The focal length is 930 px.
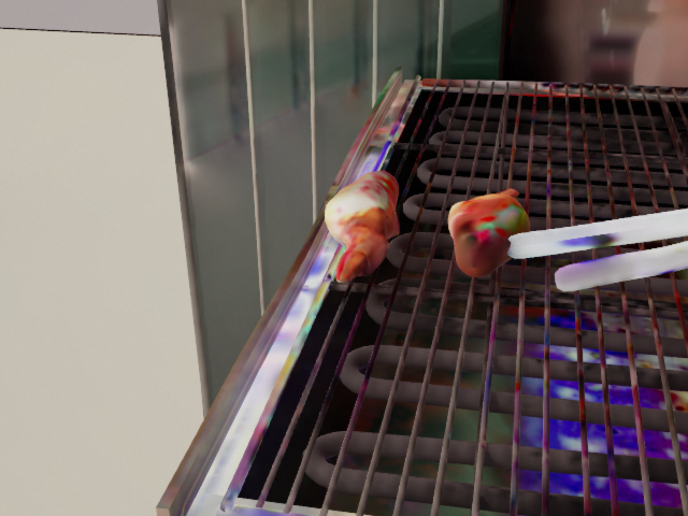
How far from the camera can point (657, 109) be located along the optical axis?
1.043m

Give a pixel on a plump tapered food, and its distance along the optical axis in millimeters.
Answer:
[499, 219], 636 millimeters

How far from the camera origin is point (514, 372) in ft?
1.886

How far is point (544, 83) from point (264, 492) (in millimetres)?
758

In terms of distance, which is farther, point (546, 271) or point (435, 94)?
point (435, 94)

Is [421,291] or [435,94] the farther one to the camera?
[435,94]

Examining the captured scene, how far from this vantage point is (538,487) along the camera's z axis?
705mm

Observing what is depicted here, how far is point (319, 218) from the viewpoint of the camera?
703 mm

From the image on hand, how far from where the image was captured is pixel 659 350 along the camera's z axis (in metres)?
0.549

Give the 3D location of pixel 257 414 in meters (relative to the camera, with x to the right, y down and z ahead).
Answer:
(-0.048, 0.086, 0.510)

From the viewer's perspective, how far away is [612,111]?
3.461 feet

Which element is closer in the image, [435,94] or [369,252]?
[369,252]

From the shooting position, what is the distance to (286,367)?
53.7cm

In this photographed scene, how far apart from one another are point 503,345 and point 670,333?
0.167m

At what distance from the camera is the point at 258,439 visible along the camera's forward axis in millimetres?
476

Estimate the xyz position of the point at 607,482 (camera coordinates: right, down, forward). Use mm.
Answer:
(202, 171, 710)

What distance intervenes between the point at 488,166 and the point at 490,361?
1.242ft

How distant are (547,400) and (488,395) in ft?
0.105
